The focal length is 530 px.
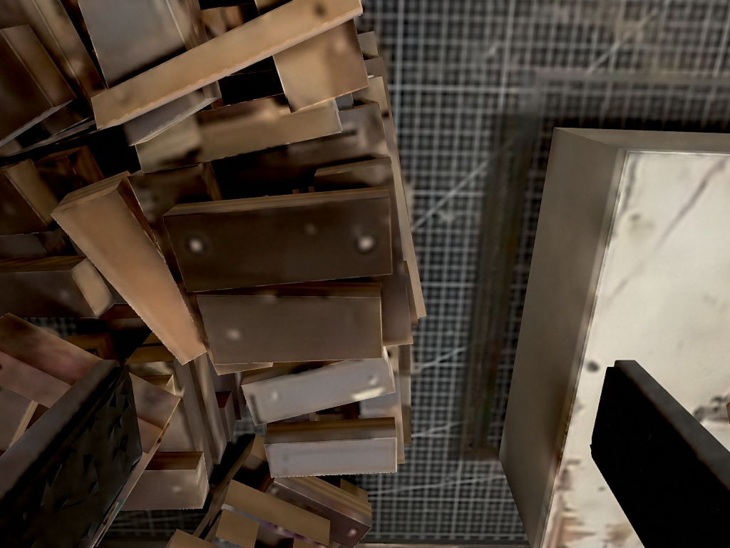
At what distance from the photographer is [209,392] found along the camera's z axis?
244 mm

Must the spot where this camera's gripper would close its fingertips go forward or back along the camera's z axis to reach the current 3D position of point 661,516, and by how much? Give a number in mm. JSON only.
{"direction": "back", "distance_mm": 24}

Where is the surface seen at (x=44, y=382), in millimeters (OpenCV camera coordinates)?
(-107, 36, 178)

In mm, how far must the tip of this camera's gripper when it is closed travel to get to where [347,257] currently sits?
51

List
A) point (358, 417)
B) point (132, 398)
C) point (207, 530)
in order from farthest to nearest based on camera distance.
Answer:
point (207, 530), point (358, 417), point (132, 398)

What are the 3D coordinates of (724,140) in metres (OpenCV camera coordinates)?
(0.151, -0.056, 0.224)

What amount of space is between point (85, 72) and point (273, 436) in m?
0.16

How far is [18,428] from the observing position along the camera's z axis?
0.643ft

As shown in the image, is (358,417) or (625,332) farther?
(358,417)

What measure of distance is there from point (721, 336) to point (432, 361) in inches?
5.47

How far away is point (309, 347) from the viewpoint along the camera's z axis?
0.529 ft

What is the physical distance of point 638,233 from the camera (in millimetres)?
194

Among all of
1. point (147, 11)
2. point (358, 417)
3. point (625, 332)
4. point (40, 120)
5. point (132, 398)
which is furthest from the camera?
point (358, 417)

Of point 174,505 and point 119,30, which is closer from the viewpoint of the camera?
point 119,30

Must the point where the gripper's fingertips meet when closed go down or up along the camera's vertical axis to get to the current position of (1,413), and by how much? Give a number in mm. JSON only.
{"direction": "down", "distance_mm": 22}

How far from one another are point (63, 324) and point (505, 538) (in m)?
0.30

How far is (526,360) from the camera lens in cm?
28.0

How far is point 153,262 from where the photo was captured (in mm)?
179

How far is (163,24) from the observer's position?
0.13 metres

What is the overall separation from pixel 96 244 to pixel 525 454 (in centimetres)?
22.4

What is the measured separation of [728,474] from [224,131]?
0.456 feet

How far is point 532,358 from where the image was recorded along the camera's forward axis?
27.1 cm

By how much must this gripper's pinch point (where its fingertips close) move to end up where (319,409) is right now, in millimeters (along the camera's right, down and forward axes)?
(-19, 28, 114)

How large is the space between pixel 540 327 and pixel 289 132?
0.545ft

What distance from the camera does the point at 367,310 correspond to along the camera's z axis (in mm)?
157

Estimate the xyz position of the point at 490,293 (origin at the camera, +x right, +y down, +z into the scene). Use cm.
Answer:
(6.7, 1.1, 28.5)

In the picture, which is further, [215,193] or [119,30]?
[215,193]
